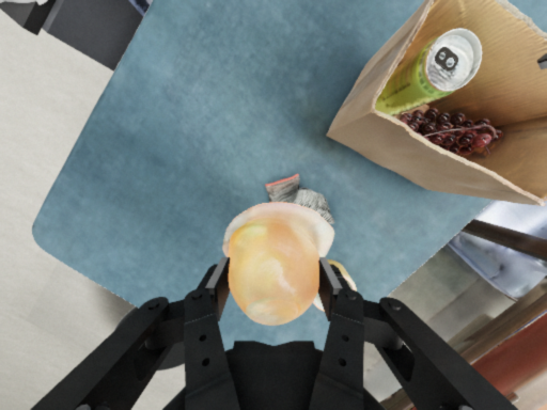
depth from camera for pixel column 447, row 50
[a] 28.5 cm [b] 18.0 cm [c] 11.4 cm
[b]
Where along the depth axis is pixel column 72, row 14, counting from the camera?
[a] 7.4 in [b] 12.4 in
[b]
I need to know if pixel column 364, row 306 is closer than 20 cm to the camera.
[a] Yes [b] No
[a]
